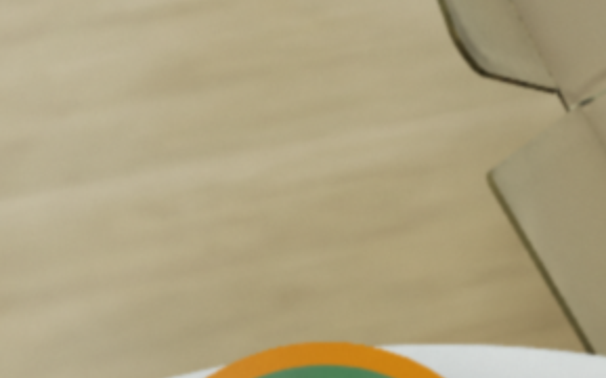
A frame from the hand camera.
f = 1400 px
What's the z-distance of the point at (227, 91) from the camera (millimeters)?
545 mm
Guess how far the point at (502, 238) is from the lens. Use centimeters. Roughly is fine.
49 cm
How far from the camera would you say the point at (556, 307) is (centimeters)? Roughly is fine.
47 cm
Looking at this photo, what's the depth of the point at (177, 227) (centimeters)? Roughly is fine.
50 cm
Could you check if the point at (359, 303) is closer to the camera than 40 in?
yes
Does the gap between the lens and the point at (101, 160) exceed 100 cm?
no
